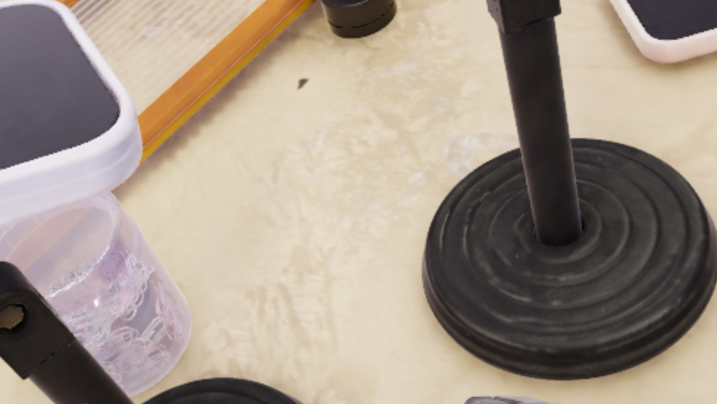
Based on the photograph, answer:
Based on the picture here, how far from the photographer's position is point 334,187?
43.7cm

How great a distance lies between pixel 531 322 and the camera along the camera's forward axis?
33.5 cm

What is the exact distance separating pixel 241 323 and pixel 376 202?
0.086 meters

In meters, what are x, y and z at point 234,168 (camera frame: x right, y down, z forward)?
(-0.065, -0.018, 0.466)

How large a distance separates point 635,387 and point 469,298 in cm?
6.7

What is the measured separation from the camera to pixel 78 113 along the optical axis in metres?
0.172

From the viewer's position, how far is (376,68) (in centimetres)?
49.0

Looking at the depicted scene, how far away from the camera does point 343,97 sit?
0.481m

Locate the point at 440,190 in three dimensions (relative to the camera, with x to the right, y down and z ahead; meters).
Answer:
(0.037, -0.005, 0.417)

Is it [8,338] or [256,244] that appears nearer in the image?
[8,338]

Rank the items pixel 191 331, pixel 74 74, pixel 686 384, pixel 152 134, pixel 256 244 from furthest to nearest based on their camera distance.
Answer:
pixel 152 134 → pixel 256 244 → pixel 191 331 → pixel 686 384 → pixel 74 74

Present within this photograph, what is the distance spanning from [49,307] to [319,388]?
0.497 feet

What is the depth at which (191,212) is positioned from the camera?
45.3 centimetres

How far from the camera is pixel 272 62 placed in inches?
20.45

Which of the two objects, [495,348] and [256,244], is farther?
[256,244]

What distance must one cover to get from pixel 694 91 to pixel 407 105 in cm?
13.3

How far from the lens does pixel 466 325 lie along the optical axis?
345mm
